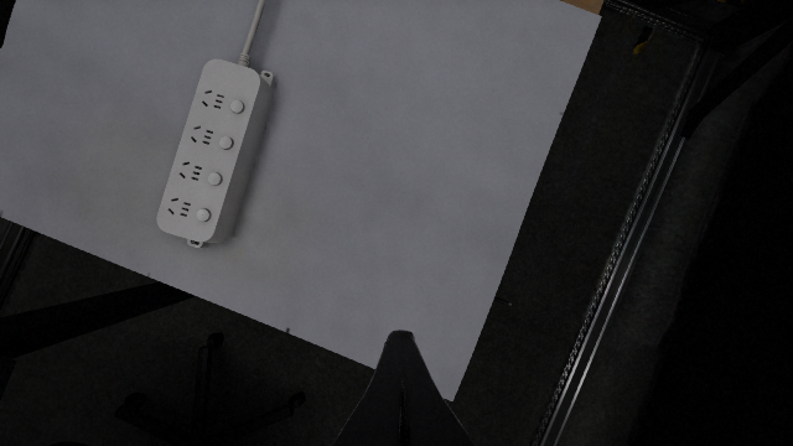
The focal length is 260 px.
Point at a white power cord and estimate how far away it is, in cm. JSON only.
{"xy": [248, 40], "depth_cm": 30.5}
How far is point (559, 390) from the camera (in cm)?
93.4
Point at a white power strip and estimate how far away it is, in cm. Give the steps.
Position in the image: (224, 157)
Edges: (188, 244), (247, 54)
Size in pixels = √((247 − 188)² + (244 − 54)²) = 199 px
Actual size ≈ 22.5 cm
Distance from the camera = focal length × actual size / size in pixels = 260 × 22.5 / 199 = 29.4 cm
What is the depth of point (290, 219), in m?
0.32
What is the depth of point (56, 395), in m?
0.99
